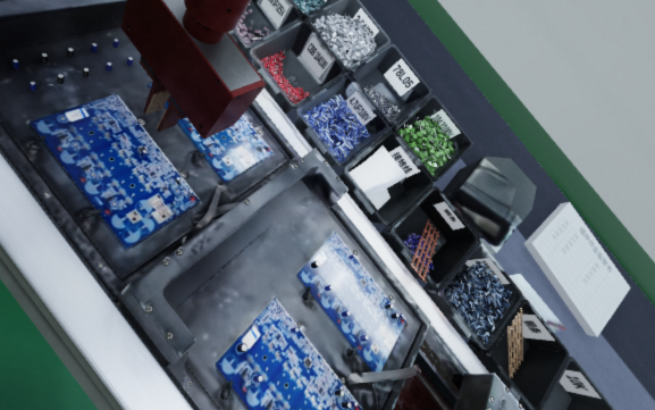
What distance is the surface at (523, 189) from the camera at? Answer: about 0.677 m
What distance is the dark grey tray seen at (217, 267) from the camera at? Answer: about 0.406 m
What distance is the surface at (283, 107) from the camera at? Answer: about 0.585 m
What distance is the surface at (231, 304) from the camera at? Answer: about 0.401 m
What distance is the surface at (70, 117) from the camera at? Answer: about 0.360 m
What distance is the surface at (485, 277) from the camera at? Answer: about 0.637 m
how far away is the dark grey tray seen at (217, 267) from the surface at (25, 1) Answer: about 0.345 m
